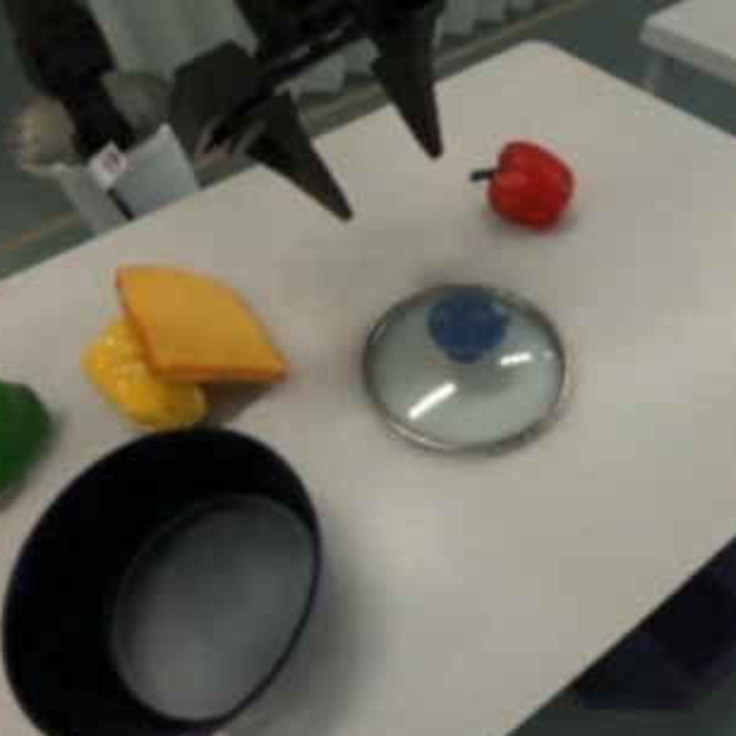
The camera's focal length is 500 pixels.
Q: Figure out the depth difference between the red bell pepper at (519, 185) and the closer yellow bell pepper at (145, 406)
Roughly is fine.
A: 11cm behind.
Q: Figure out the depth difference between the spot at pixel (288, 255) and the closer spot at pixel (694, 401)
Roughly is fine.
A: 15cm behind.
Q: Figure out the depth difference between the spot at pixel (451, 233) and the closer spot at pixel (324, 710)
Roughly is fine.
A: 24cm behind.
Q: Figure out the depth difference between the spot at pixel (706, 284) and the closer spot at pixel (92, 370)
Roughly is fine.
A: 6cm behind.
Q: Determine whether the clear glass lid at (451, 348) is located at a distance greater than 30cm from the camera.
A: yes
